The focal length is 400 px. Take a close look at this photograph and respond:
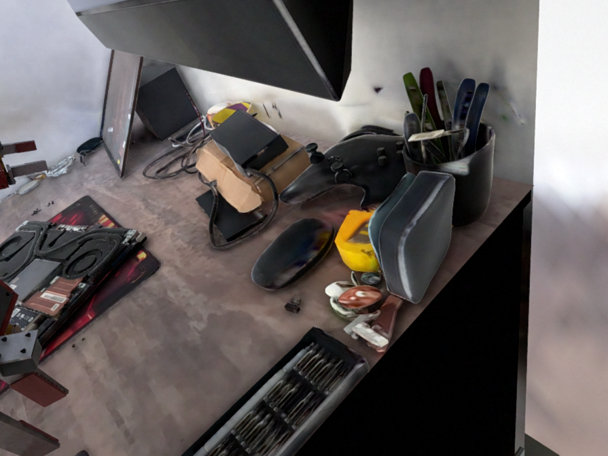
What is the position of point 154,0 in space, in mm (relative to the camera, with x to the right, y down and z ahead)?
(-123, -187, 332)

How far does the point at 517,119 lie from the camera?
40.8 cm

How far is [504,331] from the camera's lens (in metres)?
0.557

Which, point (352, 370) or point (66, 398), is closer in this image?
point (352, 370)

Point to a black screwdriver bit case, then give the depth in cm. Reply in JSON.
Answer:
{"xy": [255, 444], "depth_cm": 30.5}

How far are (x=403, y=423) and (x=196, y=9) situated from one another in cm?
43.5

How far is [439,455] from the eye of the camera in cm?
55.4

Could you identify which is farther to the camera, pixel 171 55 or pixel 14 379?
pixel 171 55

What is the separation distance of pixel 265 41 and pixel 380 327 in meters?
0.247

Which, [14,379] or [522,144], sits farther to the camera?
[522,144]

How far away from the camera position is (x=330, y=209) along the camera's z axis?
0.525 m

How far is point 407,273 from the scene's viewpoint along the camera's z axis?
1.095ft

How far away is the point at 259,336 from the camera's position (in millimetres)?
405

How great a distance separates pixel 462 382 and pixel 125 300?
0.453m

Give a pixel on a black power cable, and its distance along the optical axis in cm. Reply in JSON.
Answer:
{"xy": [213, 183], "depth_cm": 64.3}

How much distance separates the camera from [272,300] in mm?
436

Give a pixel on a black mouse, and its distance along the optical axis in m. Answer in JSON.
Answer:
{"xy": [306, 247], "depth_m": 0.449}

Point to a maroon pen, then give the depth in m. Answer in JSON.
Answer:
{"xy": [429, 83], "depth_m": 0.403}

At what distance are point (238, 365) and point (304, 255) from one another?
134mm

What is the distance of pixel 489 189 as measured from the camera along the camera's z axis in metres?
0.403

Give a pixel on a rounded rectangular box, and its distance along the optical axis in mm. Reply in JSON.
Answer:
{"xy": [403, 232], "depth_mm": 319}

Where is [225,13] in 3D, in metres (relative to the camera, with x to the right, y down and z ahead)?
(-0.048, -0.131, 0.248)
